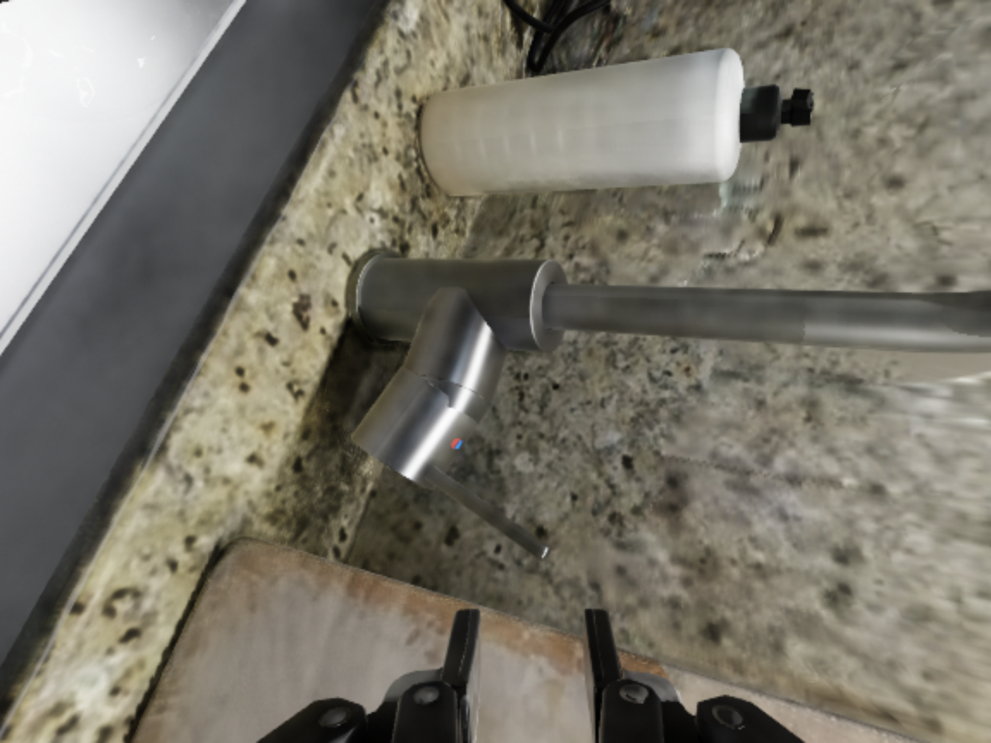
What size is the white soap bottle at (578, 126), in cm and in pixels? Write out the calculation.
Physical size ≈ 17.5 cm
Edge pixels: (418, 140), (739, 113)
Apparent size = √((739 − 418)² + (140 − 113)²) = 322 px
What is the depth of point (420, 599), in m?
0.20
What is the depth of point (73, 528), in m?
0.20
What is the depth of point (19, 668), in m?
0.18
